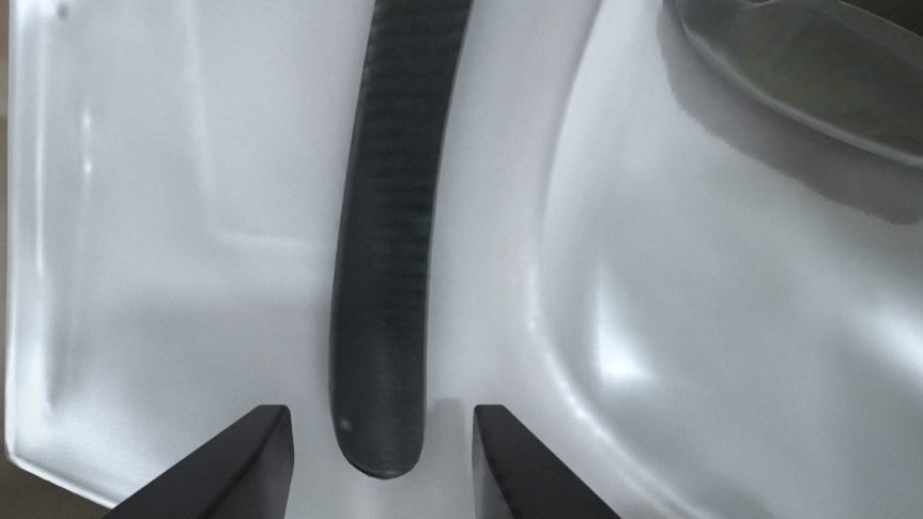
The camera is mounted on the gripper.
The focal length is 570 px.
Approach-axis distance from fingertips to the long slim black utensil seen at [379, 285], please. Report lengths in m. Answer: 0.014 meters
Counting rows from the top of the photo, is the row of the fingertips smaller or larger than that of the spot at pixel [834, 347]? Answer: larger
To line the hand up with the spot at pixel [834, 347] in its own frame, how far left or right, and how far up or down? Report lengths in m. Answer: right by 0.116 meters / down by 0.022 meters
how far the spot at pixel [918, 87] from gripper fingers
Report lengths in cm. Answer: 14.4 centimeters
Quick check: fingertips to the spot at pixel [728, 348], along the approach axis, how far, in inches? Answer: 2.4 inches
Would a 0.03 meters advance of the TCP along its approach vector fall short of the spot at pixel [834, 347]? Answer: yes
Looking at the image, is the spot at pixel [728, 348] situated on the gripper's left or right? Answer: right
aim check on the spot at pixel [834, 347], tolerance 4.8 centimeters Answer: no
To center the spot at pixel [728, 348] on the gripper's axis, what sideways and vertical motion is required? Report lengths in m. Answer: right by 0.083 meters / down by 0.019 meters
